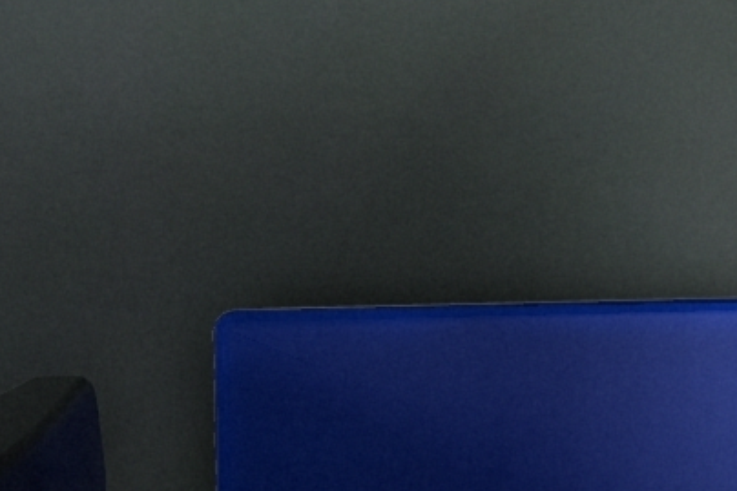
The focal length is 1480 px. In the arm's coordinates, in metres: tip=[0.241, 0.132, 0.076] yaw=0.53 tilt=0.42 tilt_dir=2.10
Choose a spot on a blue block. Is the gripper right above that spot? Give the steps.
Blue block: at (515, 404)
Spot straight below the gripper: (565, 422)
Gap right in the image ≈ -0.003 m
Gap up in the image ≈ 0.002 m
Image right, in the arm's axes = (cos(yaw), sin(yaw)) = (cos(0.53), sin(0.53)) = (0.863, 0.506)
Image up, in the arm's axes = (-sin(yaw), cos(yaw)) = (-0.506, 0.863)
Move = gap right × image right + gap up × image up = -0.003 × (0.863, 0.506) + 0.002 × (-0.506, 0.863) = (-0.004, 0.000) m
Target = tip + move = (0.241, 0.132) + (-0.004, 0.000) = (0.237, 0.132) m
Distance to move = √((-0.004)² + 0.000²) = 0.004 m
Lined up (within 0.02 m)? 0.004 < 0.02, so yes
